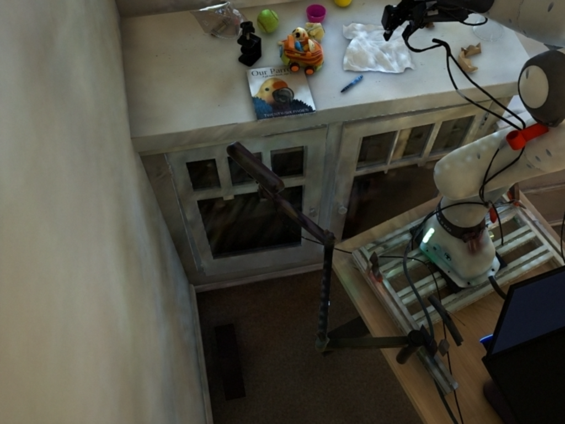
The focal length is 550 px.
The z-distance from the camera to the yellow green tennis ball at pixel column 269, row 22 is 1.6 metres.
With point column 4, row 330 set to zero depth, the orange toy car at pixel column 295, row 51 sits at 1.0 metres.
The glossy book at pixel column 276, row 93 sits 1.5 metres from the camera.
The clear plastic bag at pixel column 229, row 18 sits 1.5 metres from the camera.
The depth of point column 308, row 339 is 2.3 metres.
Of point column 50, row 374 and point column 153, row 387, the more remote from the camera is point column 153, row 387.
